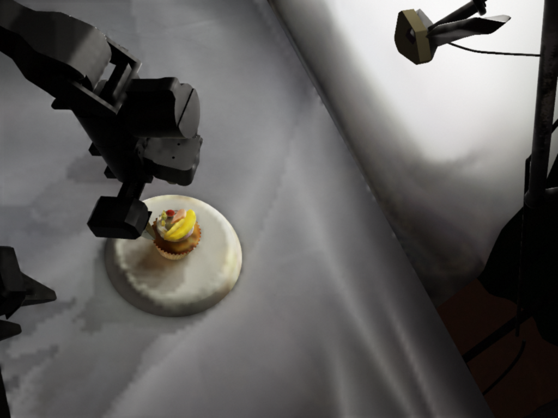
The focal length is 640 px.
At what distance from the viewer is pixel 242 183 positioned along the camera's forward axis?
101.3cm

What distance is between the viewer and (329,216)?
1.012 meters

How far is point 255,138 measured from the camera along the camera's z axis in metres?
1.064

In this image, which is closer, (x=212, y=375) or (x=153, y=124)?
(x=153, y=124)

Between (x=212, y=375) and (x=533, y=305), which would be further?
(x=533, y=305)

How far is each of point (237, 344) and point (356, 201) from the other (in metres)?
0.316

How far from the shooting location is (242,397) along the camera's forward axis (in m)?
0.837

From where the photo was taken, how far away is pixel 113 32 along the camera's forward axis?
112.6cm

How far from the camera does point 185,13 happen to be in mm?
1186

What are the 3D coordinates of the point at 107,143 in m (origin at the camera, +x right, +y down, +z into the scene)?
(-0.186, -0.071, 0.692)

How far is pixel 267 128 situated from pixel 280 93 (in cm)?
8.5

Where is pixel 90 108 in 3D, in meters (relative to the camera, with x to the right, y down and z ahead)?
(-0.187, -0.100, 0.632)

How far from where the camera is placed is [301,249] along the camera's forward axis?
97.0 centimetres

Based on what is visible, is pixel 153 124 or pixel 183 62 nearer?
pixel 153 124

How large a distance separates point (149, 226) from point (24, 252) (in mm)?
224

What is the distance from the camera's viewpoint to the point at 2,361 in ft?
2.632

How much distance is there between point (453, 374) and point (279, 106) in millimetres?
523
